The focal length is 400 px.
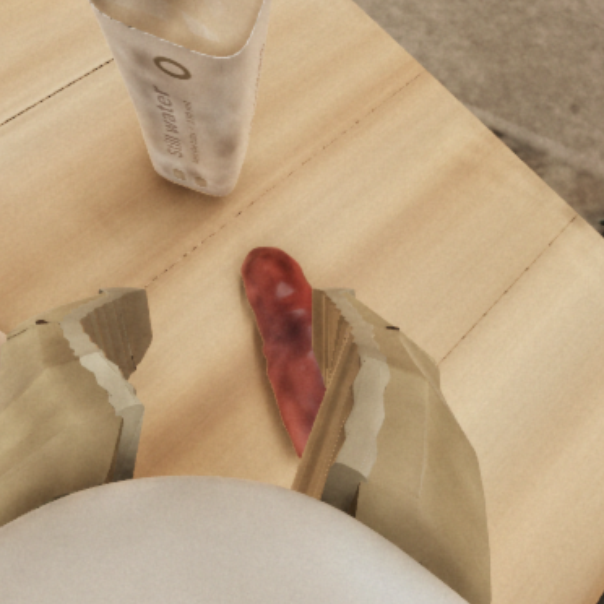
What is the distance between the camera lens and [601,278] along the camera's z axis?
12.22 inches

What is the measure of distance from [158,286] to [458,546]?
218 mm

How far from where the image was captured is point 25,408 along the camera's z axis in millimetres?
74

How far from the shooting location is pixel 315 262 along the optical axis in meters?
0.27

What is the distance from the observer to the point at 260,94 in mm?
277

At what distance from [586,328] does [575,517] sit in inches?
4.55

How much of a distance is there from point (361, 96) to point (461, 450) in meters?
0.29

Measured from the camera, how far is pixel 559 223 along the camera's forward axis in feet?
1.02

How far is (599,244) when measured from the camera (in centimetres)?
31.5

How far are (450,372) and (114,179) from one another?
0.25m

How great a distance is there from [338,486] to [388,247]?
0.23m

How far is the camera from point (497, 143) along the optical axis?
0.31 meters

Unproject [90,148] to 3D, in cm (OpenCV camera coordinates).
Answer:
(-14.7, -10.6, 24.4)

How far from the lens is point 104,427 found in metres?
0.07

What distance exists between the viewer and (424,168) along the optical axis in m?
0.29

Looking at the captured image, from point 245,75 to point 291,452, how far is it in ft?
0.67

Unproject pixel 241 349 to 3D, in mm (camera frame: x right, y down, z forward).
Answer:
(-40, 27, 249)

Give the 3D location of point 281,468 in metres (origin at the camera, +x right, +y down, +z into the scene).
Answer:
(-0.015, 0.092, 0.245)
